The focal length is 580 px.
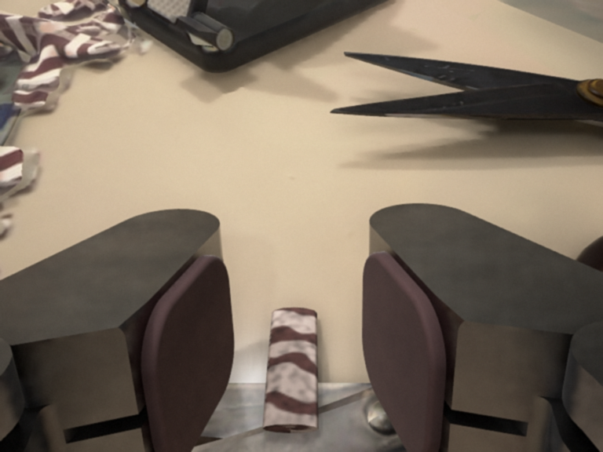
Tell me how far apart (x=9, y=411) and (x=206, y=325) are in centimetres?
3.8

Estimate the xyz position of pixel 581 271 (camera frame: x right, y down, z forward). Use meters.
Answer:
(0.044, 0.007, 0.091)

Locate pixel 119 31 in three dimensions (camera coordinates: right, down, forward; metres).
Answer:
(-0.080, -0.086, 0.257)

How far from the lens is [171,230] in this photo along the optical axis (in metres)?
0.112

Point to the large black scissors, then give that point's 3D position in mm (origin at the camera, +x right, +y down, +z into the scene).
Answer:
(538, 101), at (78, -41, 191)

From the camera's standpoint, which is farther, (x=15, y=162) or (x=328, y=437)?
(x=15, y=162)

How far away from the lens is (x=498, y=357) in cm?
7.9

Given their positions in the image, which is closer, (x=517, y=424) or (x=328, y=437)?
(x=517, y=424)

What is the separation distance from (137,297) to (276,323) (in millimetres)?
60

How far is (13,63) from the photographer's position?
0.778 ft

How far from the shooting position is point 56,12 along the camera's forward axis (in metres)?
0.267

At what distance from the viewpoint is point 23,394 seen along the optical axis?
8.0 cm

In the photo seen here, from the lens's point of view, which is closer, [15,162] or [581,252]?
[581,252]

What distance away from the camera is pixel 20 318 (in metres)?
0.083

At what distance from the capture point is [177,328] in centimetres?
9.1

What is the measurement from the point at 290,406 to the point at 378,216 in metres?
0.044

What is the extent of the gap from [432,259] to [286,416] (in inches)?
1.89

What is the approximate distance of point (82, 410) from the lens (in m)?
0.083
